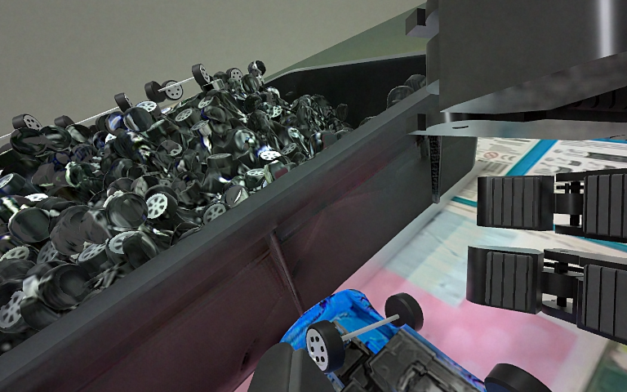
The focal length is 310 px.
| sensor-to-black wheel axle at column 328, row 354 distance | 12.1 centimetres. |
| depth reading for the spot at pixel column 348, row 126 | 35.9 centimetres. |
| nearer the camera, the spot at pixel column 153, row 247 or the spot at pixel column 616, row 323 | The spot at pixel column 616, row 323. |
